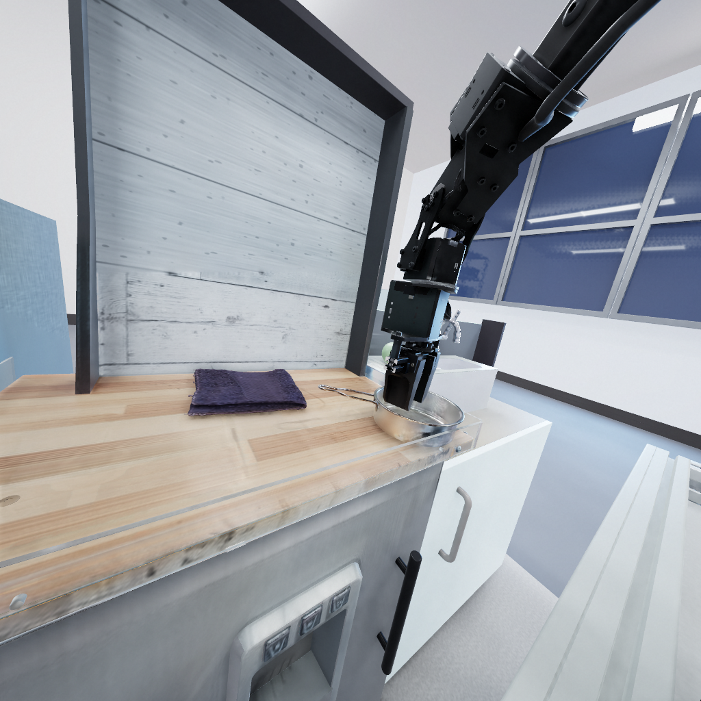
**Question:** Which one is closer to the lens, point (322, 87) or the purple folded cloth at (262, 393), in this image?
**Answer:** the purple folded cloth at (262, 393)

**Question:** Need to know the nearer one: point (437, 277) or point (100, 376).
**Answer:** point (437, 277)

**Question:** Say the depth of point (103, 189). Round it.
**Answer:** 0.24 m

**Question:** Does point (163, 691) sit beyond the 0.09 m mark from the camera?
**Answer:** yes

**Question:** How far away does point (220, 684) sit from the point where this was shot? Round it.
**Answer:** 0.19 m

